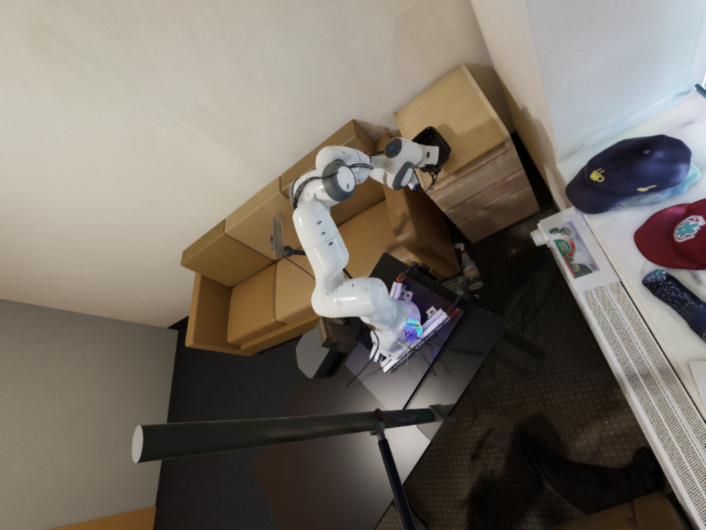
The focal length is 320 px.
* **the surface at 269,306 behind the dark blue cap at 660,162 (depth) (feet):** 5.0
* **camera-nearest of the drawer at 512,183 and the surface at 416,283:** surface at 416,283
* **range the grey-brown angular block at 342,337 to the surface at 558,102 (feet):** 3.2
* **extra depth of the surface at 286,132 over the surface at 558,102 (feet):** 2.9
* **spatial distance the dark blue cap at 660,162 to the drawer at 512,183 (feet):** 2.3
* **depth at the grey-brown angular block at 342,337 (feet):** 3.9
